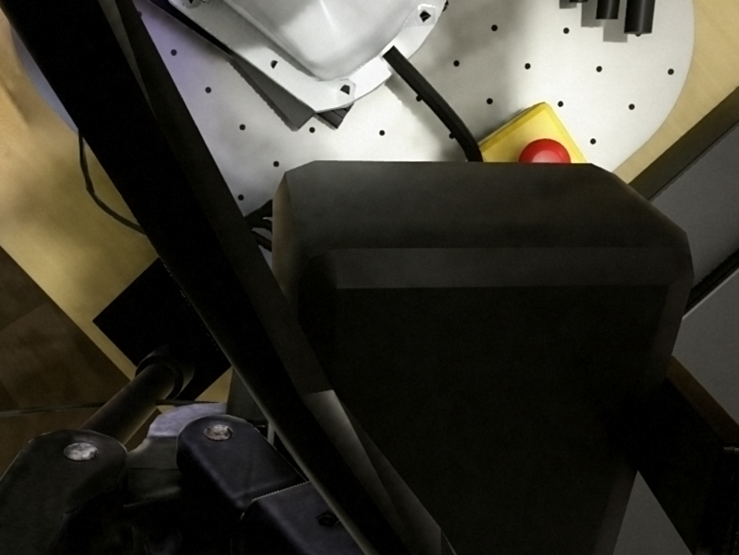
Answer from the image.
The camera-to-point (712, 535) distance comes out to 135 mm.
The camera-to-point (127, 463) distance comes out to 109 mm.
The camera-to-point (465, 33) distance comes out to 646 mm.
